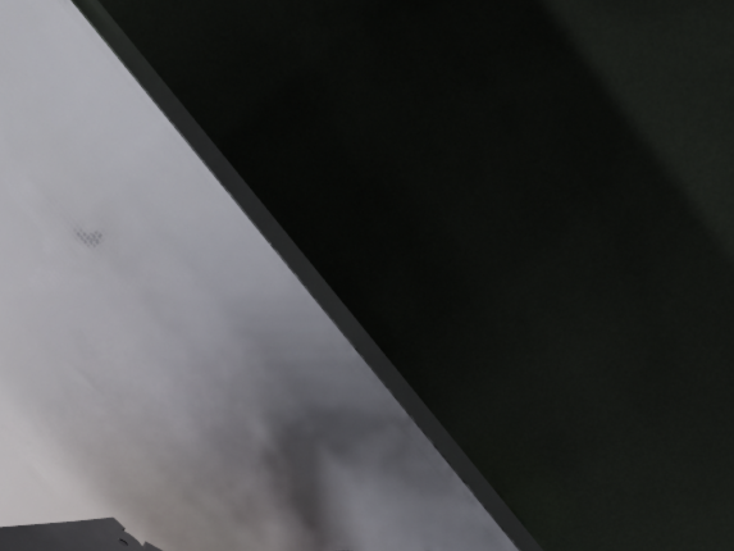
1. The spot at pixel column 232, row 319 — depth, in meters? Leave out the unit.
0.216
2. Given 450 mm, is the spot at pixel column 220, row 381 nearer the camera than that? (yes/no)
Yes.
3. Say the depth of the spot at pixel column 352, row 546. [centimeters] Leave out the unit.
23.3
